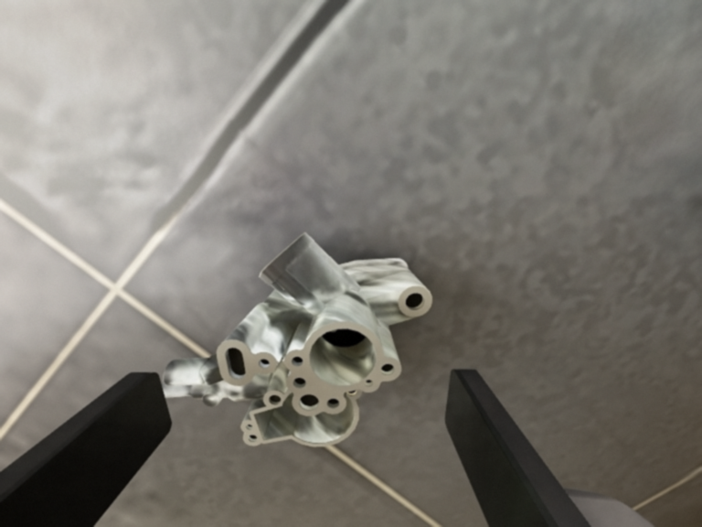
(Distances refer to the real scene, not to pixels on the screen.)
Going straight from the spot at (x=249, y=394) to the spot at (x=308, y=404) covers 4.1 centimetres.
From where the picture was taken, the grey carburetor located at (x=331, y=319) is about 8.1 centimetres away.
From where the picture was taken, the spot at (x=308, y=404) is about 8.9 centimetres away.
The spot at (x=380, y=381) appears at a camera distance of 8.4 centimetres.
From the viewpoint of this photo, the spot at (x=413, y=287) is 10.4 centimetres away.
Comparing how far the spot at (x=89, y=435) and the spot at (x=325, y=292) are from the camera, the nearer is the spot at (x=89, y=435).
